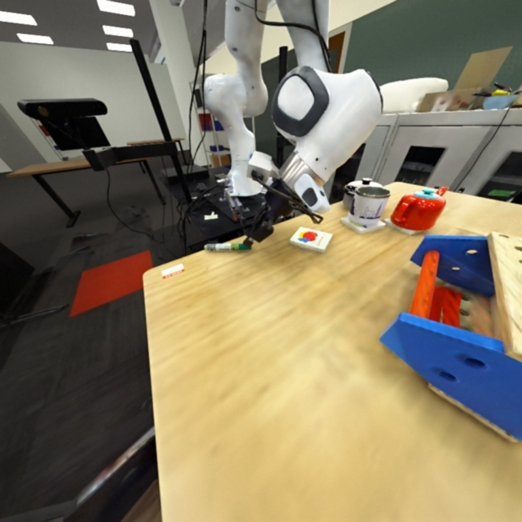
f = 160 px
How long is the white mug at x=375, y=203 in actual size? 128 mm
How far is it from the white mug at x=375, y=203 over to the red teapot at x=425, y=209? 124 mm
Work out how far the white mug at x=375, y=203 is from the camera's viewpoint. 454 mm
